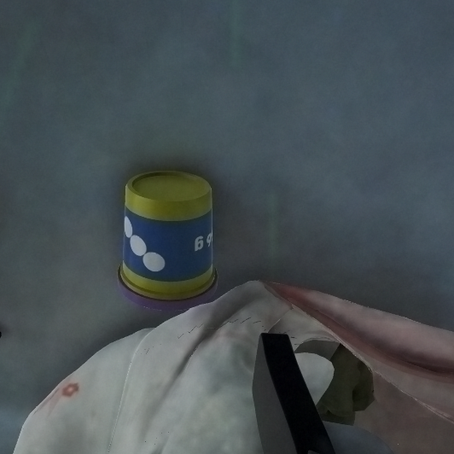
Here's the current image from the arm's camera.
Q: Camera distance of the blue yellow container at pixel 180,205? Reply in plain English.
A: It's roughly 16 centimetres from the lens.
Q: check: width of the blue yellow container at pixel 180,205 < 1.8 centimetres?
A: No.
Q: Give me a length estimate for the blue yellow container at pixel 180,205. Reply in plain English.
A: I'd guess 6 centimetres.
